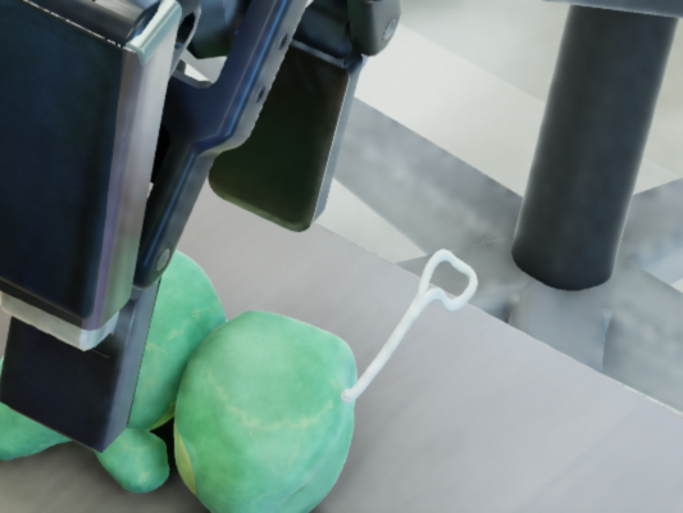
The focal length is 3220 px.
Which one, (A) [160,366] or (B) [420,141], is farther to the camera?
(B) [420,141]

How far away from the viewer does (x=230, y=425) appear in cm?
55.9

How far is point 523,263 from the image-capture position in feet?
5.000

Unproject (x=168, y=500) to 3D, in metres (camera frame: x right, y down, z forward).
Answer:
(-0.031, 0.044, 0.579)

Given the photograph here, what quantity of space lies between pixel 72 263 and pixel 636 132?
1.010 m

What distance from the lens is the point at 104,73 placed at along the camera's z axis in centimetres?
45.5

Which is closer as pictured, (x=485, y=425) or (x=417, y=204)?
(x=485, y=425)

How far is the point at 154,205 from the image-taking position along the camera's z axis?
49.9 cm

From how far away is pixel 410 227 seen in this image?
5.275 feet

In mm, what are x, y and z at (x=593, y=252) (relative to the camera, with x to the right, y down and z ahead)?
(118, -2, 1508)

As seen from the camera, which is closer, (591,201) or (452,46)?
(591,201)

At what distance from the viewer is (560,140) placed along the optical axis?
1476 mm

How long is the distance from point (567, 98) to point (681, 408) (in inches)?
6.76

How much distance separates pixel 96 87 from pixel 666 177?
148.4 centimetres

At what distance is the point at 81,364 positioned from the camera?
0.524 meters

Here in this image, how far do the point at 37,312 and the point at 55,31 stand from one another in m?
0.066

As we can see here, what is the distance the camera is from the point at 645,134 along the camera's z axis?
4.850 ft
